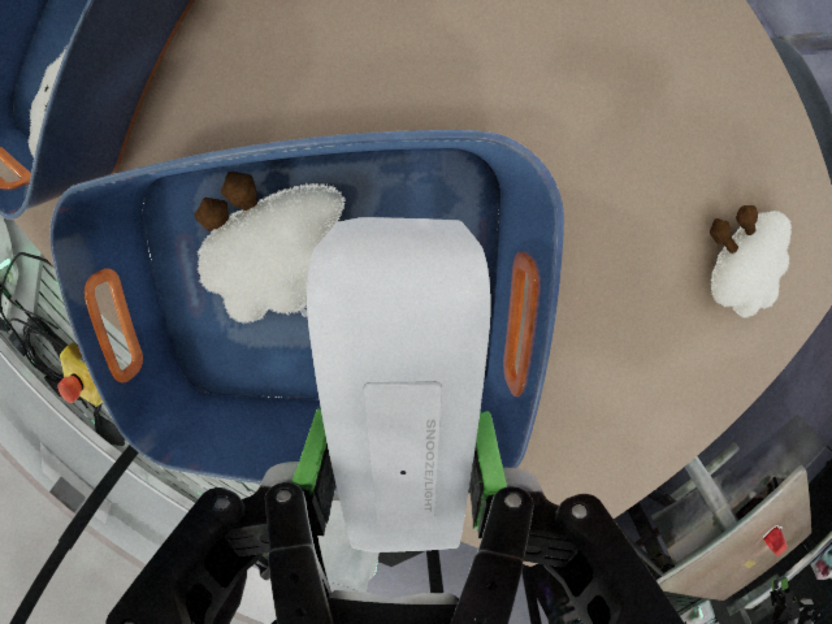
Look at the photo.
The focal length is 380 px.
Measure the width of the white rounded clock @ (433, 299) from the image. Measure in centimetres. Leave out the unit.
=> 4.5
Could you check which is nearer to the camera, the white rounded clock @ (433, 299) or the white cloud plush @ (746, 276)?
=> white rounded clock
